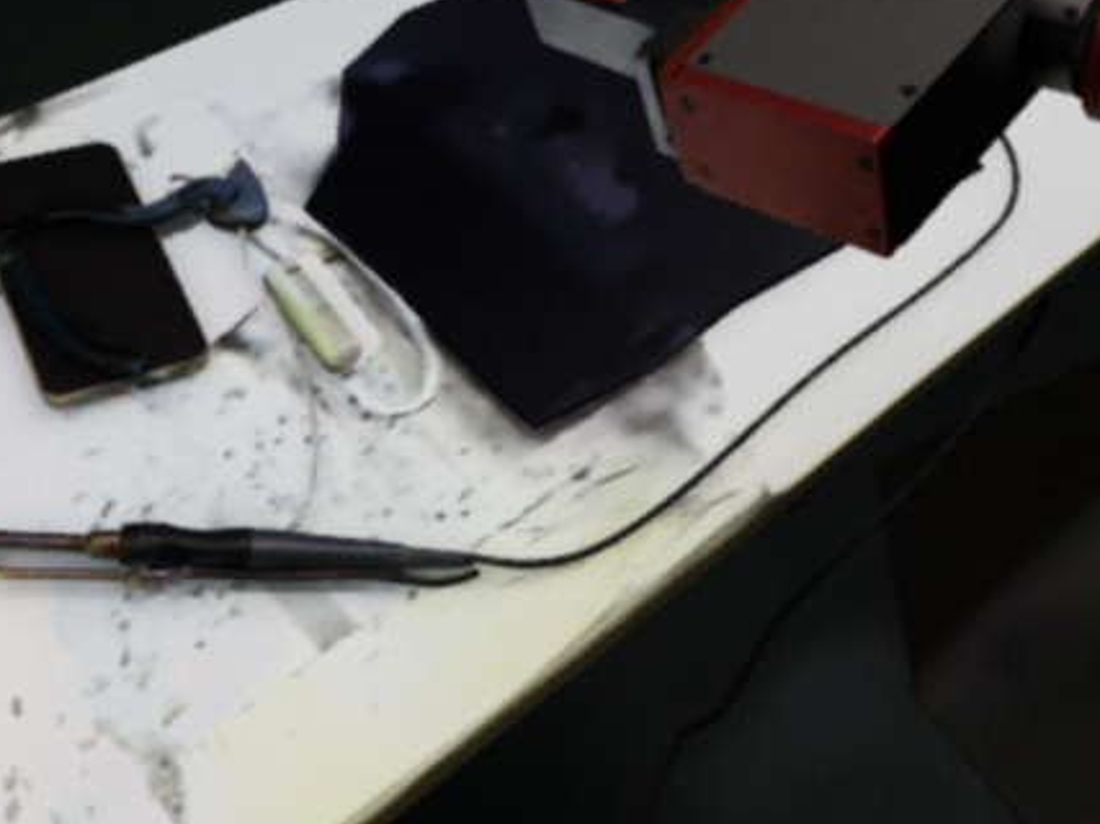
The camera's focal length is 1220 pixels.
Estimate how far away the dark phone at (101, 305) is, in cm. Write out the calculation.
Physical span ~ 8.0 cm
Endpoints: (18, 336), (179, 278)
Apparent span = sqrt((179 - 18)**2 + (336 - 278)**2) = 171 px
Depth = focal length * physical span / apparent span = 1220 * 8.0 / 171 = 57.1 cm
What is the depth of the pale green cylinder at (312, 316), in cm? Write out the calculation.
Physical span ~ 6.7 cm
Endpoints: (272, 262), (351, 367)
Apparent span = sqrt((351 - 272)**2 + (367 - 262)**2) = 131 px
Depth = focal length * physical span / apparent span = 1220 * 6.7 / 131 = 62.4 cm
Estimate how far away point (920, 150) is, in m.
0.319
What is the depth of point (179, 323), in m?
0.586
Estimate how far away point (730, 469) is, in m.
0.595
